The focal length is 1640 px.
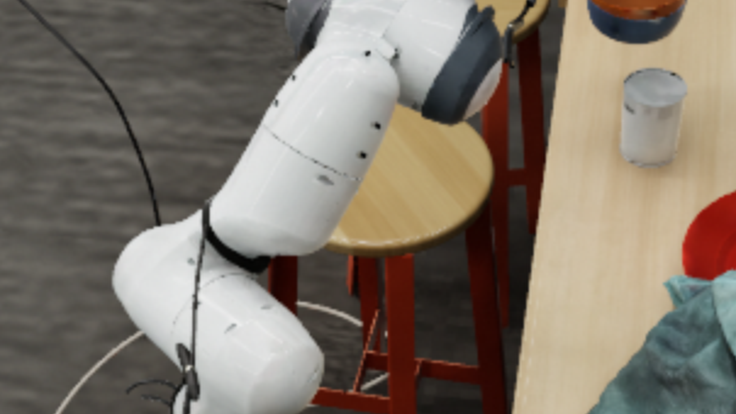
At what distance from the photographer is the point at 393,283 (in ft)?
7.795

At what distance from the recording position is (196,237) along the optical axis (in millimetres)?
1530

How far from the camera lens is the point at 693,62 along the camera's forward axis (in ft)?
6.912

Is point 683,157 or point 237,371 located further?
point 683,157

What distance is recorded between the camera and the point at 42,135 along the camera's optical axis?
3.538 meters

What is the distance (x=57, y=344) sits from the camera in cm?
307.9

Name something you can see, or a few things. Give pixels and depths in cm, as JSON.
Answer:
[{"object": "white can", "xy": [642, 93], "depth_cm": 191.5}, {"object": "blue bowl", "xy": [603, 25], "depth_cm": 195.2}, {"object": "stool", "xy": [413, 181], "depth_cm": 242.4}]

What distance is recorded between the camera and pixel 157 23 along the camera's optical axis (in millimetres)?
3825

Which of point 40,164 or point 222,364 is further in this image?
point 40,164

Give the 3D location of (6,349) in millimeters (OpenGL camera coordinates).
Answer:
(-684, -269, -3074)

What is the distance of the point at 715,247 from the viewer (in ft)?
6.005

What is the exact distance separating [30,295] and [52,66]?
2.403 feet

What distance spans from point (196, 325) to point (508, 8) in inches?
55.39

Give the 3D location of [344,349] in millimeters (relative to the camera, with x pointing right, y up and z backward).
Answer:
(-43, -266, -3045)

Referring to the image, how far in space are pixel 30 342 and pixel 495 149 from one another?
38.12 inches

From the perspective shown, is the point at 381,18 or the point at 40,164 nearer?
the point at 381,18

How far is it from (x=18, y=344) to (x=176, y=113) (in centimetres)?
72.2

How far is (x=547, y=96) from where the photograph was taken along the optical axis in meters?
3.574
